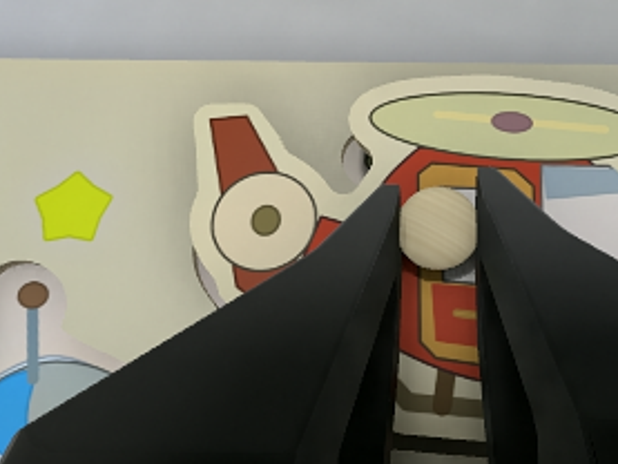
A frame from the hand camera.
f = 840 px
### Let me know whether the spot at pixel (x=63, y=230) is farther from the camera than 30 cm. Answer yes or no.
No.

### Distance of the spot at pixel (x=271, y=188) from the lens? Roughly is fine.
Looks like 14 cm.

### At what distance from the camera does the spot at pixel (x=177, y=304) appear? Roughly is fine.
Depth: 15 cm.

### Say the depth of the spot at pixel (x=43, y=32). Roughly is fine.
Close to 17 cm.

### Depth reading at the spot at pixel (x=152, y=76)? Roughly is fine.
It's about 16 cm away.

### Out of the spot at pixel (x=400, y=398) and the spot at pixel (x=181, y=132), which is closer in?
Looks like the spot at pixel (x=400, y=398).

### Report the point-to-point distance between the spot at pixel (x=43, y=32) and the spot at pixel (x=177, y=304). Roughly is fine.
6 cm

